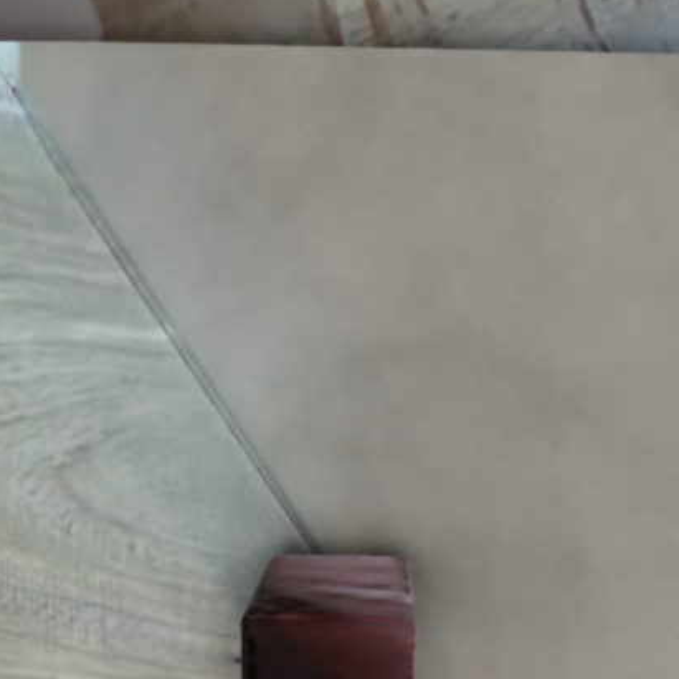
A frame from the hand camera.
Operator: How far away from the viewer does the pinkish block seen at (301, 673) sit?
Robot: 16.2 centimeters.
Operator: Compute the depth of pixel (161, 463) in camera coordinates.
Robot: 21.5 centimeters.
Operator: Estimate how far from the lens pixel (618, 395) is.
Robot: 20.8 centimeters.
